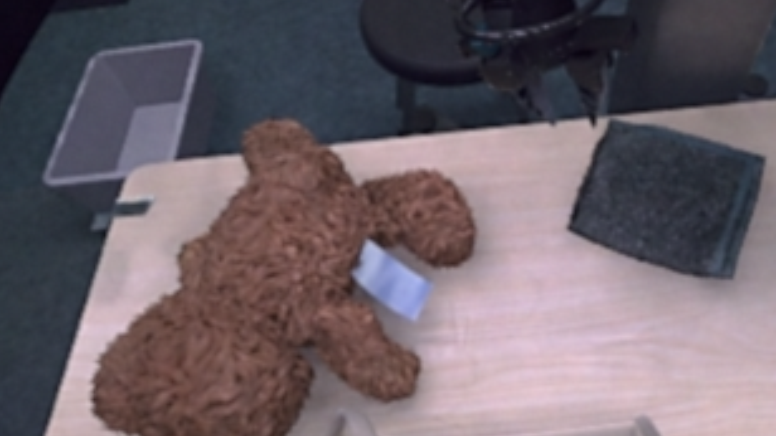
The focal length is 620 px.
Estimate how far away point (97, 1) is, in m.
1.948
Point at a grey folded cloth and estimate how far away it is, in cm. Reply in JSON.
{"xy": [696, 192], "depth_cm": 57.9}
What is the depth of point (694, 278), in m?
0.536
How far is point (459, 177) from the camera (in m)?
0.630
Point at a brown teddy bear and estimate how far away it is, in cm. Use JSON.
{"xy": [215, 336], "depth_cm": 42.5}
